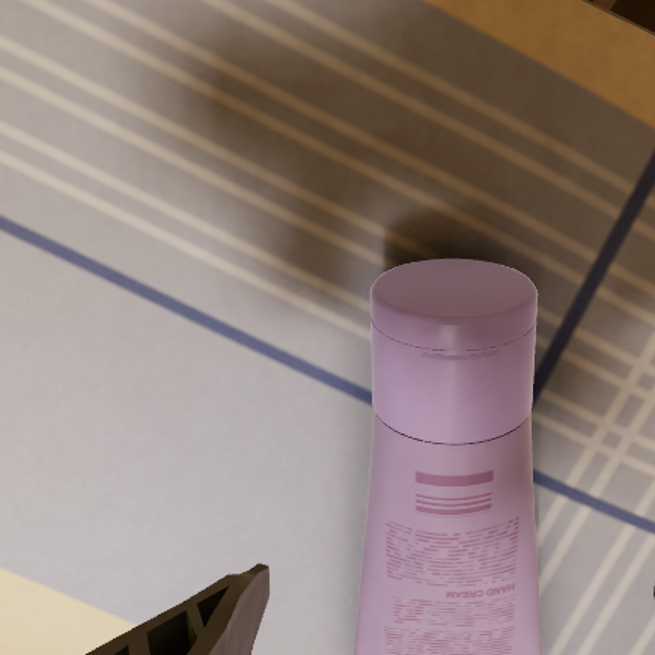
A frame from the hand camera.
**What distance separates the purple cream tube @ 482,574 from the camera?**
Looks like 6.0 in.

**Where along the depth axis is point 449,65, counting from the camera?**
It's 5.7 in away.

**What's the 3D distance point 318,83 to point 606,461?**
roughly 3.9 in

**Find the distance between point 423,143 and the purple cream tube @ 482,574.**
3.4 in or so.

